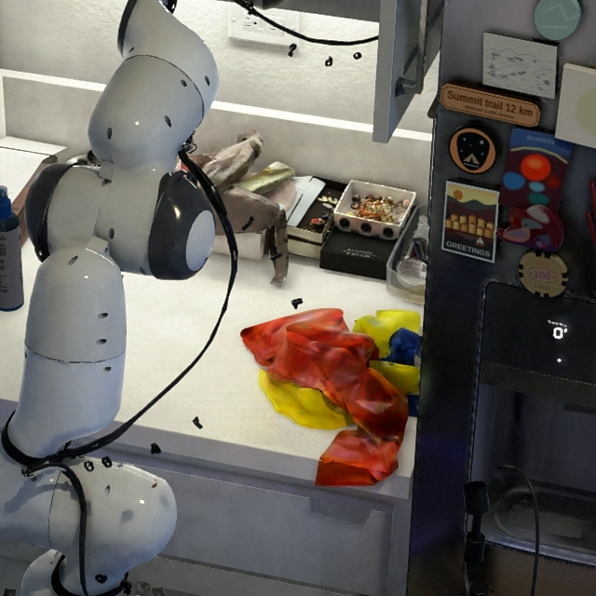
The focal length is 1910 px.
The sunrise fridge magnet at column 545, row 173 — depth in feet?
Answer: 6.9
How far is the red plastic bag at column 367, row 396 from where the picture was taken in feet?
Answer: 8.5
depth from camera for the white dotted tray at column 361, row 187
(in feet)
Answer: 9.9
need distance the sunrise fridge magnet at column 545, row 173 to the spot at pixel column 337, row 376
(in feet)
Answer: 2.0
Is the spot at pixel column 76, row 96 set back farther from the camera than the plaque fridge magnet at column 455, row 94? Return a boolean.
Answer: True
